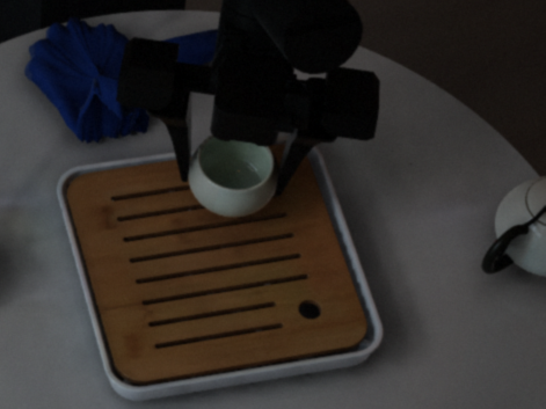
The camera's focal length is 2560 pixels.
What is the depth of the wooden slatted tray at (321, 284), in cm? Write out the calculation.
Real size ≈ 18.9 cm
Opposite edges: (90, 283), (338, 241)
Apparent size = sqrt((338 - 90)^2 + (283 - 241)^2) = 252 px
Distance from the camera = focal length * real size / apparent size = 2560 * 18.9 / 252 = 192.0 cm
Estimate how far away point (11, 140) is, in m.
1.96
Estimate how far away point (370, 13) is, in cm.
307.2
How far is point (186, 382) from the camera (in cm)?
181.0
